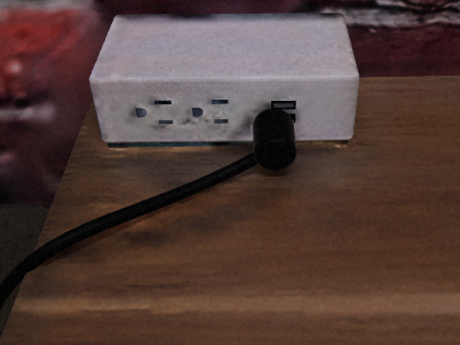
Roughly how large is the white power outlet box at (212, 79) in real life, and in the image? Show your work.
True size ≈ 13.7 cm
Edges: (89, 81), (359, 77)
Size in the image = √((359 - 89)² + (81 - 77)²) = 270 px
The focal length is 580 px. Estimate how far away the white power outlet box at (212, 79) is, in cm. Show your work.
Depth = focal length · true size / size in the image = 580 · 13.7 / 270 = 29.4 cm
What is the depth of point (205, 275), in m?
0.256
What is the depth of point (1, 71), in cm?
37.4
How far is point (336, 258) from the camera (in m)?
0.263
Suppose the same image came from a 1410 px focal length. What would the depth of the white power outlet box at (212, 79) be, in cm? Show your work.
Depth = focal length · true size / size in the image = 1410 · 13.7 / 270 = 71.5 cm
